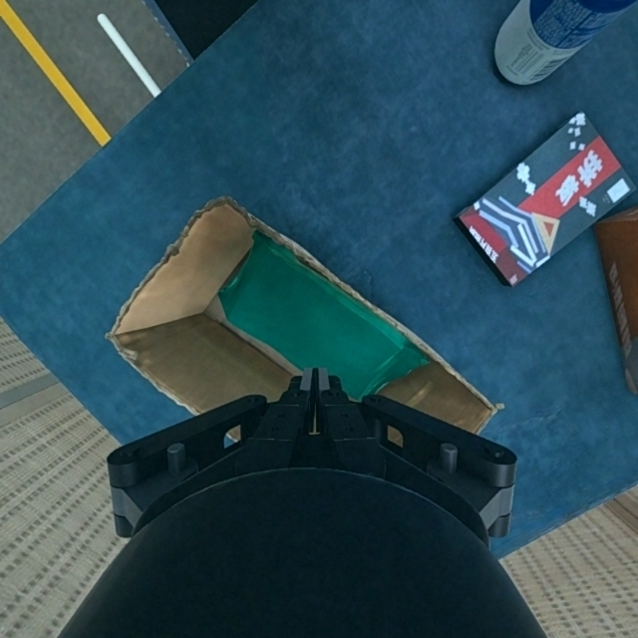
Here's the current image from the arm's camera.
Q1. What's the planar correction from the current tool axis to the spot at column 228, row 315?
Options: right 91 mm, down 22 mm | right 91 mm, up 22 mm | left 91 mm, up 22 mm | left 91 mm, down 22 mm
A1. left 91 mm, up 22 mm

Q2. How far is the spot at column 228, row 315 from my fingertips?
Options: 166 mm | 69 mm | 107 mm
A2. 166 mm

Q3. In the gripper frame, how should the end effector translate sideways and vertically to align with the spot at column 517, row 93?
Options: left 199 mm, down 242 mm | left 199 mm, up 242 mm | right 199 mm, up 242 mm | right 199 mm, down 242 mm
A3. right 199 mm, up 242 mm

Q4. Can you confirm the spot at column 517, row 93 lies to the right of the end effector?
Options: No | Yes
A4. Yes

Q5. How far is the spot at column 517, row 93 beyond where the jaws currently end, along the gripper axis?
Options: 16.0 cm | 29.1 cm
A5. 16.0 cm

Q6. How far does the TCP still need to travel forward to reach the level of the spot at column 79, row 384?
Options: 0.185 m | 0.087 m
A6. 0.185 m

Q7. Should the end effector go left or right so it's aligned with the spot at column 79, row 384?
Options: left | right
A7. left

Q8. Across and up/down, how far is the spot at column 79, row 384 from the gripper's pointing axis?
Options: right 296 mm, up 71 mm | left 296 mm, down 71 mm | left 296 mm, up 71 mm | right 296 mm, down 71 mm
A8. left 296 mm, down 71 mm

